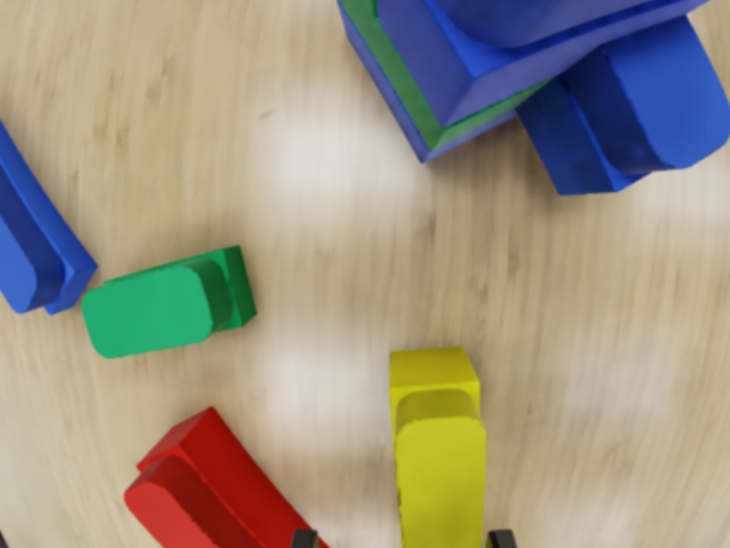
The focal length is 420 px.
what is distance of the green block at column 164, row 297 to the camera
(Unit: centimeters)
roughly 13.9 centimeters
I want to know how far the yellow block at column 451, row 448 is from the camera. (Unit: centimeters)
roughly 12.0 centimeters
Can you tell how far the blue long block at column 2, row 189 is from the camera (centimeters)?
roughly 14.9 centimeters
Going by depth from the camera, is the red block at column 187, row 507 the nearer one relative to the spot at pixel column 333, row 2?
yes
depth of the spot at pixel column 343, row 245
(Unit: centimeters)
roughly 17.2 centimeters
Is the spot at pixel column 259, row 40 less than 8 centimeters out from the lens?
no
